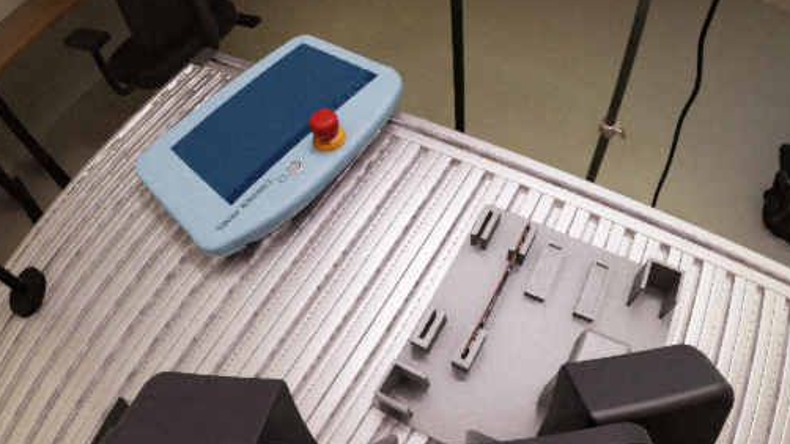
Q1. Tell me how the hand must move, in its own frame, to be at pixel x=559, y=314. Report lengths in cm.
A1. The fingertips will meet pixel x=559, y=314 after a gripper-frame move of 11.9 centimetres to the right, 8.7 centimetres down and 20.5 centimetres forward.

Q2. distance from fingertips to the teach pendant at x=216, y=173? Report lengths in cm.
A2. The distance separating the teach pendant at x=216, y=173 from the fingertips is 38.9 centimetres.

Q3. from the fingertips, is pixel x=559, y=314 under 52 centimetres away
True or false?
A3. true

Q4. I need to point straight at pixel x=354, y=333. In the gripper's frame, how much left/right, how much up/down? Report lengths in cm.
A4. The alignment correction needed for pixel x=354, y=333 in gripper coordinates is 6.0 centimetres to the left and 10.7 centimetres down.

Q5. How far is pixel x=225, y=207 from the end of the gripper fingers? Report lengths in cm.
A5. The Euclidean distance from the gripper fingertips to pixel x=225, y=207 is 34.6 centimetres.

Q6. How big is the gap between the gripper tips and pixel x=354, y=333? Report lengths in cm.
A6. The separation between the fingertips and pixel x=354, y=333 measures 24.7 centimetres.

